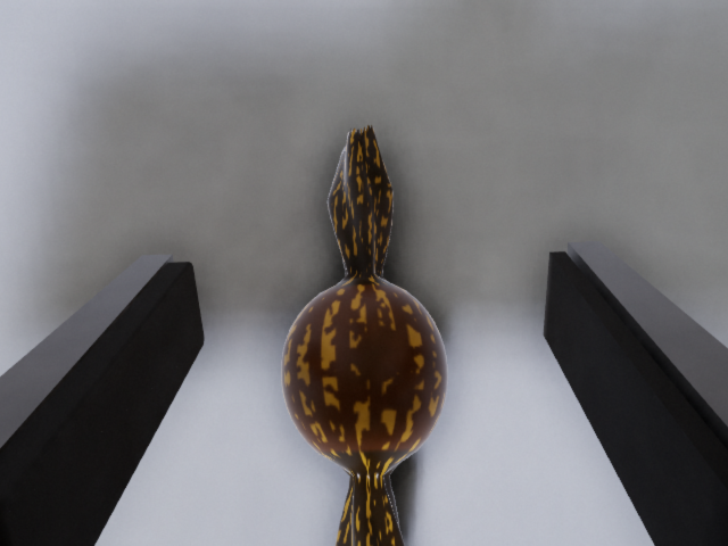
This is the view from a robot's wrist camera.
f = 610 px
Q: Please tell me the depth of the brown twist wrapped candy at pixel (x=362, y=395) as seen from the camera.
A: 0.079 m
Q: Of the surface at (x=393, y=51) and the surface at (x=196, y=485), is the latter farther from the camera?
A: No
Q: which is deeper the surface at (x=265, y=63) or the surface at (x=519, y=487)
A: The surface at (x=265, y=63)
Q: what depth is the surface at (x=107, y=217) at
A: 0.114 m
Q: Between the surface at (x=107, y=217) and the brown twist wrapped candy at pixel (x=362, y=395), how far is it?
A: 0.064 m
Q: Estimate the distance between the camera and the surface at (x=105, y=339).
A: 0.061 m
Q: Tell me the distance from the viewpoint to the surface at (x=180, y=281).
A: 0.076 m
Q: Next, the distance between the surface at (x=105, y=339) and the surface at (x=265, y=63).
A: 0.079 m
